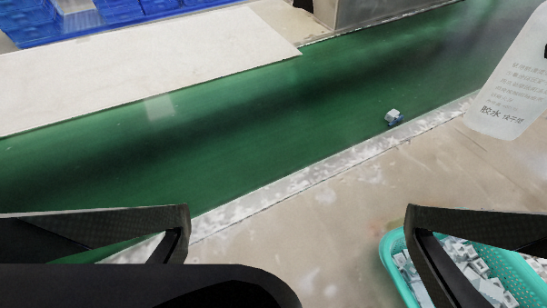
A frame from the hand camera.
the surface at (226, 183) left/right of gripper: Left
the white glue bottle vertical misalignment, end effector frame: 77 mm up
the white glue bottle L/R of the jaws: Right
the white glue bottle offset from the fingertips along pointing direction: 183 mm
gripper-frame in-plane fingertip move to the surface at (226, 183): 118 mm left, 82 mm down
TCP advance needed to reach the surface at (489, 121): 223 mm
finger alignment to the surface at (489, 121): 268 mm right, 31 mm up
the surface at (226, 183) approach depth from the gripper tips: 292 mm
